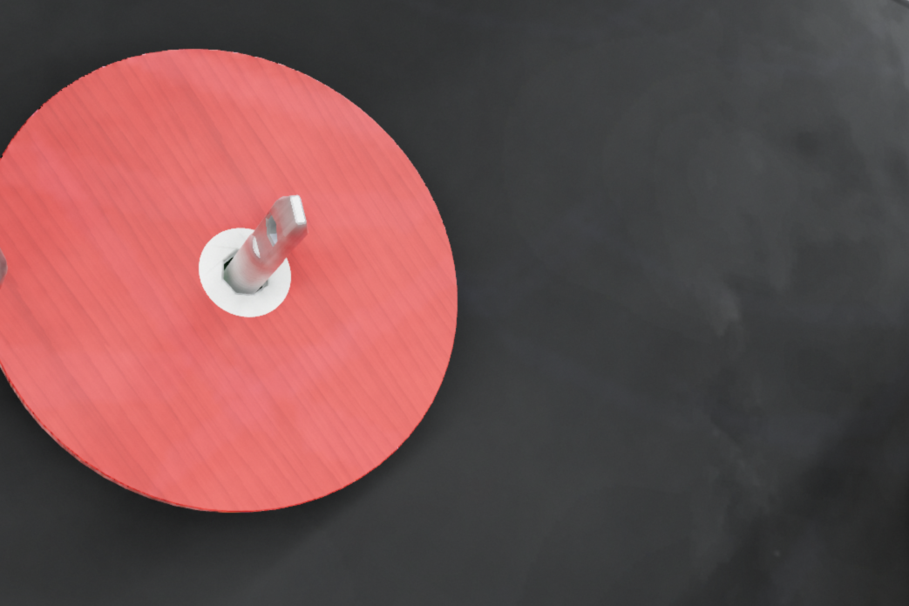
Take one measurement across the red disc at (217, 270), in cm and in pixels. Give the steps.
Actual size ≈ 12.3 cm
Edge pixels: (204, 49), (232, 512)
Apparent size = √((232 - 204)² + (512 - 49)²) = 464 px
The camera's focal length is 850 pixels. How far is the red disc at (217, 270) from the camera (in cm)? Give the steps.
Depth = focal length × actual size / apparent size = 850 × 12.3 / 464 = 22.5 cm
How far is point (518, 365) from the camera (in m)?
0.312
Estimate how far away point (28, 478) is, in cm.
23.5
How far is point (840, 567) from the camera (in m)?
0.367
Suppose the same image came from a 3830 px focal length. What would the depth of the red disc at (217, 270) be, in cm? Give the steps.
Depth = focal length × actual size / apparent size = 3830 × 12.3 / 464 = 101.5 cm
